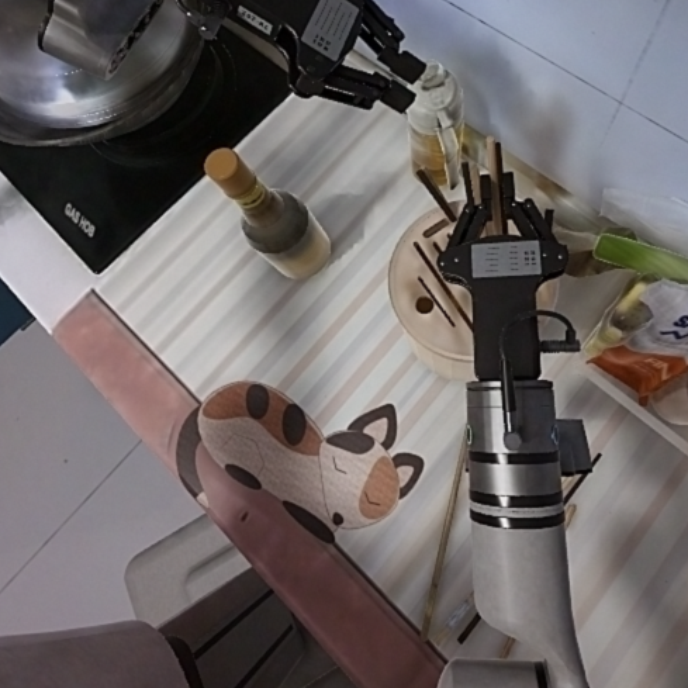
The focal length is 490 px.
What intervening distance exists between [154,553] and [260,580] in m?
0.321

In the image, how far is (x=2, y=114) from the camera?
0.679 meters

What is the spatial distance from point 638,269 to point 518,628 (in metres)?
0.344

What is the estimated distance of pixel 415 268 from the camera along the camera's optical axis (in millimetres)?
437

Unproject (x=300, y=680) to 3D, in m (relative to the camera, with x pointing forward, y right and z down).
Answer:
(1.114, -0.067, 0.639)

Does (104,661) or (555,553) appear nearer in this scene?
(555,553)

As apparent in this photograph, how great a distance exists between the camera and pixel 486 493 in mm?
301

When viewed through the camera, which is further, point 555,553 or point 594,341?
point 594,341

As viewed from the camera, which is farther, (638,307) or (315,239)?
(315,239)

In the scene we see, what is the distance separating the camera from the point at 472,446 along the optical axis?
12.42 inches

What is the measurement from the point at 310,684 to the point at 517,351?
1.070 meters

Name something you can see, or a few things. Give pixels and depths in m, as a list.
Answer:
- brown bottle (277, 228): 0.545 m

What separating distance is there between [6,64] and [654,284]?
2.547 ft

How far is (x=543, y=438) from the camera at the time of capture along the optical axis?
29.4 centimetres

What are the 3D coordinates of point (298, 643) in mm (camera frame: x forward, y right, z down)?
(1102, -71, 568)

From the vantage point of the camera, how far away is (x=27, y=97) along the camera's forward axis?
628 mm

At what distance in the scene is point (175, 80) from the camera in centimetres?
58.4

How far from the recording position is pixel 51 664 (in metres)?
0.424
